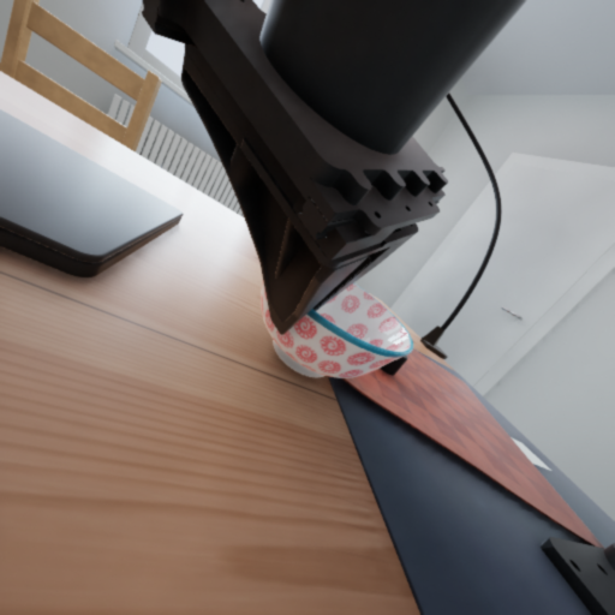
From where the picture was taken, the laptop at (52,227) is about 0.143 meters away.
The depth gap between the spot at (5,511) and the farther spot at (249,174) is 0.048 meters.
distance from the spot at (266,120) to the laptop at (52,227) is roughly 0.144 meters
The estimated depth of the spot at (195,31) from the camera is 0.077 meters.
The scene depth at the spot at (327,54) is 0.065 meters.
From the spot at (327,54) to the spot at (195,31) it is 0.043 meters.
